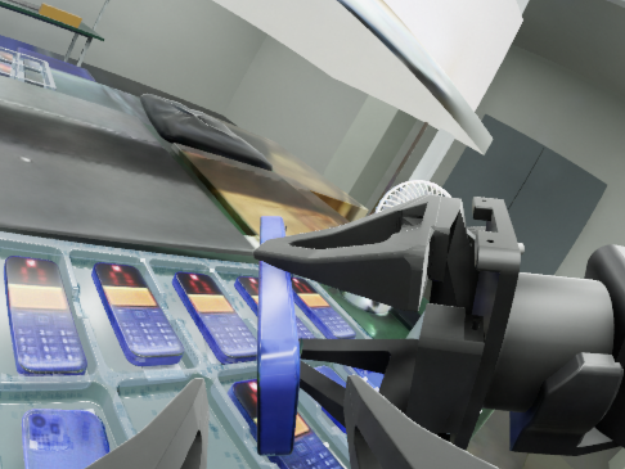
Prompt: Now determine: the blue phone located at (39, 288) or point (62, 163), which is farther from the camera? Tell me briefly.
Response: Point (62, 163) is deeper.

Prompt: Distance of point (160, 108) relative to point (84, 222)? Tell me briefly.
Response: My estimate is 794 millimeters.

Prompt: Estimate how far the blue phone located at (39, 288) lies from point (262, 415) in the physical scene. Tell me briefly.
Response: Around 252 millimeters, point to point.

